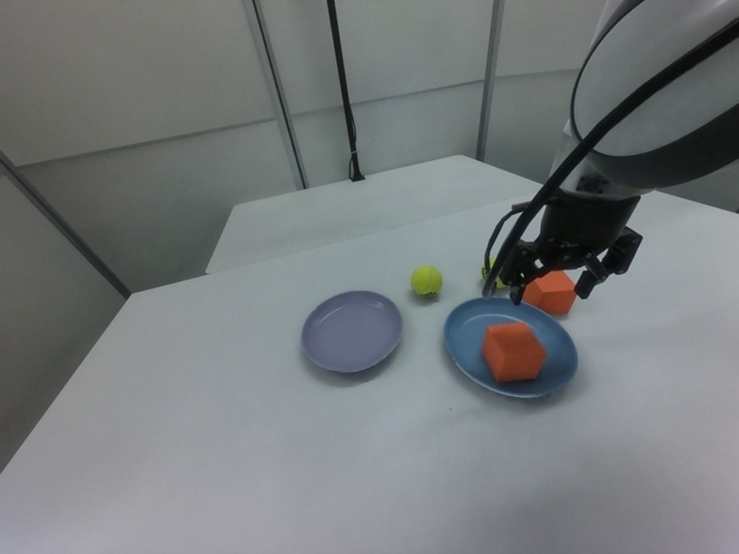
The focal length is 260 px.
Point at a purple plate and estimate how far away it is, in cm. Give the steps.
Position in the image: (356, 335)
Endpoints: (302, 347), (401, 314)
Size in the image = sqrt((401 - 302)**2 + (347 - 314)**2) = 104 px
Real size ~ 19.8 cm
Distance from the camera = focal length * real size / size in the image = 260 * 19.8 / 104 = 49.5 cm
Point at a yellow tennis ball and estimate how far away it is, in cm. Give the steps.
Position in the image: (424, 277)
Endpoints: (411, 277), (442, 284)
Size in the image = sqrt((442 - 411)**2 + (284 - 277)**2) = 32 px
Real size ~ 6.6 cm
Distance from the camera = focal length * real size / size in the image = 260 * 6.6 / 32 = 53.6 cm
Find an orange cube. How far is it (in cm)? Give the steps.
Position in the image: (514, 360)
Endpoints: (484, 355), (543, 348)
Size in the image = sqrt((543 - 484)**2 + (355 - 348)**2) = 59 px
Real size ~ 9.0 cm
Distance from the camera = focal length * real size / size in the image = 260 * 9.0 / 59 = 39.7 cm
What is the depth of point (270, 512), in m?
0.316
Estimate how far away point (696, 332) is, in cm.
42.3
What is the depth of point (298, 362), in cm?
48.1
